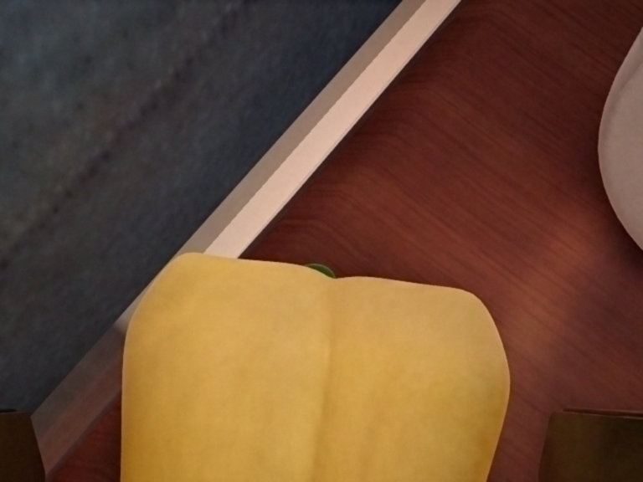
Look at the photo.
which nearer pixel (581, 476) or pixel (533, 75) ... pixel (581, 476)
point-to-point distance pixel (414, 291)–pixel (450, 188) (centimetres) ... 5.3
closer to camera (pixel (74, 197) vs pixel (188, 372)) ... pixel (188, 372)
pixel (551, 398) range from camera (centimetres) ... 11.8
viewer distance to pixel (414, 291) (centimetres) ... 7.7
measured depth of pixel (450, 188) (centimetres) ... 12.7
straight-line distance pixel (551, 398) to pixel (74, 197) (centimetres) ... 8.5
